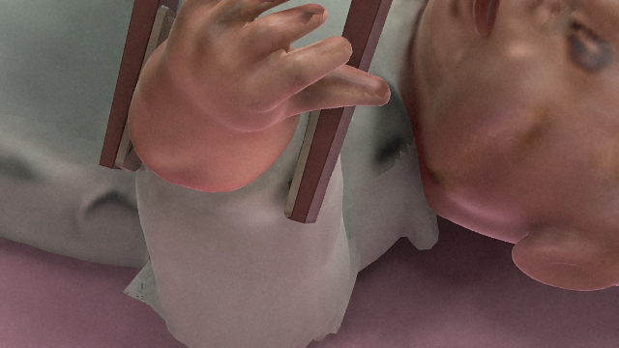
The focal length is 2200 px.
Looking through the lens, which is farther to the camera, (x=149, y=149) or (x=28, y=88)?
(x=28, y=88)

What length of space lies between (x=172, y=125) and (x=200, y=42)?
0.033 meters

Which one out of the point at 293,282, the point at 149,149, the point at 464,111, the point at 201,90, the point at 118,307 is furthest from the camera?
the point at 118,307

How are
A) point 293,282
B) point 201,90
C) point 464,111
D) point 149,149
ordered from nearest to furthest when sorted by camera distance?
point 201,90 < point 149,149 < point 293,282 < point 464,111

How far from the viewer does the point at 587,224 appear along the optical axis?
0.628 meters

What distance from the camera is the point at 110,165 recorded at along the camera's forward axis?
0.524 metres

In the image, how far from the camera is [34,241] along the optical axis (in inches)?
26.35

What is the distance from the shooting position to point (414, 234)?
2.203 ft

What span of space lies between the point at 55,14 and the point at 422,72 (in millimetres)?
110

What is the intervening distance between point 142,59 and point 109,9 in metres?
0.131

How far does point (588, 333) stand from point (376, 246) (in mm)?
76

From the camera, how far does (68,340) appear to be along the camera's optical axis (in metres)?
0.664

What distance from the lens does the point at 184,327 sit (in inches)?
23.86

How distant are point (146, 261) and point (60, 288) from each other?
0.032 meters

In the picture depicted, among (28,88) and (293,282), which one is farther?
(28,88)

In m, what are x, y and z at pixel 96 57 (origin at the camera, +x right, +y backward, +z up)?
(-0.062, -0.643, 0.034)

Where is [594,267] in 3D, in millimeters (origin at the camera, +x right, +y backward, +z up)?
(82, -632, -27)

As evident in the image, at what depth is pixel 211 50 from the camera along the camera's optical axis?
18.40 inches

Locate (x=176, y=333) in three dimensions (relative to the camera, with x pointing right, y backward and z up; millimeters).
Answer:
(-37, -617, -45)

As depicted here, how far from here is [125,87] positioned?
1.717ft

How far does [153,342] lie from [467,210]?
10.4cm

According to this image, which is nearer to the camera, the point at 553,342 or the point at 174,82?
the point at 174,82

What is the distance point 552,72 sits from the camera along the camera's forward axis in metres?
0.609
